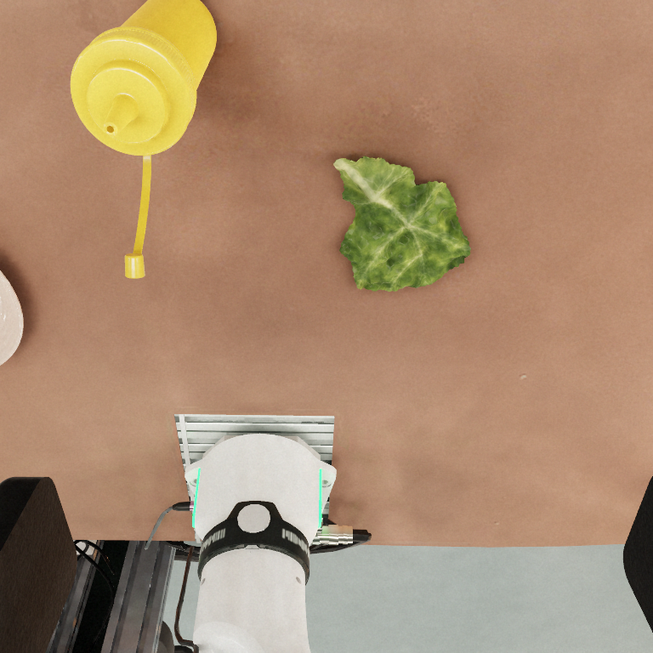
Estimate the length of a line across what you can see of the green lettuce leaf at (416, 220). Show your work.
Real size: about 10.2 cm
Edges: (349, 225), (458, 218)
Size in pixels = sqrt((458 - 349)^2 + (225 - 218)^2) = 109 px
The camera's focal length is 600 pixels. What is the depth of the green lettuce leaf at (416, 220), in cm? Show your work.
Depth = focal length * real size / size in pixels = 600 * 10.2 / 109 = 56.1 cm
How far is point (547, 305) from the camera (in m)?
0.638
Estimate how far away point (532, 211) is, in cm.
56.8
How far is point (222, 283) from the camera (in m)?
0.610
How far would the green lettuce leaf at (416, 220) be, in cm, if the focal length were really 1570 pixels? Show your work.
Depth = focal length * real size / size in pixels = 1570 * 10.2 / 109 = 146.9 cm
